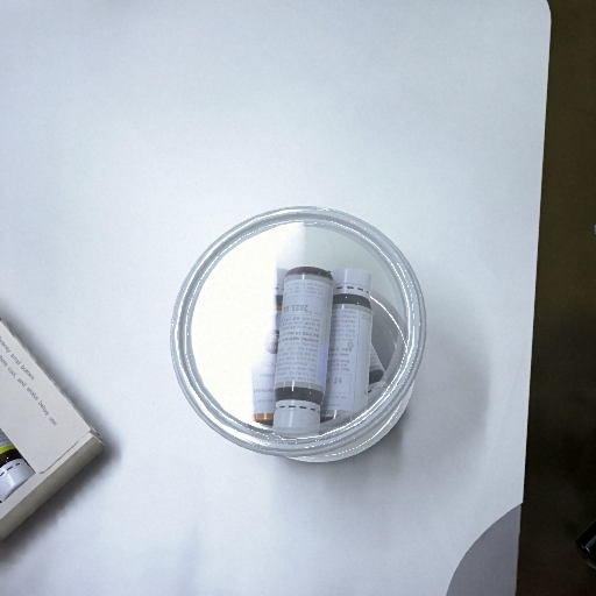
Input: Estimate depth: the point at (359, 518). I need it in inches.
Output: The range from the camera to the point at (359, 518) is 19.6 inches.
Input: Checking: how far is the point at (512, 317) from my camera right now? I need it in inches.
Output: The photo places the point at (512, 317) at a depth of 20.3 inches.
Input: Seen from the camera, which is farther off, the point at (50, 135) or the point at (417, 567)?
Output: Between the point at (417, 567) and the point at (50, 135), the one that lies farther from the camera is the point at (50, 135).
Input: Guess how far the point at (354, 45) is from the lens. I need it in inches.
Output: The point at (354, 45) lies at roughly 22.9 inches from the camera.
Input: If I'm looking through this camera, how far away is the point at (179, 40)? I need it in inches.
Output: From the viewpoint of this photo, the point at (179, 40) is 23.7 inches away.
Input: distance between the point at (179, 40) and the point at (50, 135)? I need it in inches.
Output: The Euclidean distance from the point at (179, 40) to the point at (50, 135) measures 3.8 inches.
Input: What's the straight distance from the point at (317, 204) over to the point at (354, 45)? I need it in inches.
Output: Measured point to point, the point at (317, 204) and the point at (354, 45) are 4.0 inches apart.
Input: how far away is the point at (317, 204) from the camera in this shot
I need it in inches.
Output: From the viewpoint of this photo, the point at (317, 204) is 21.8 inches away.
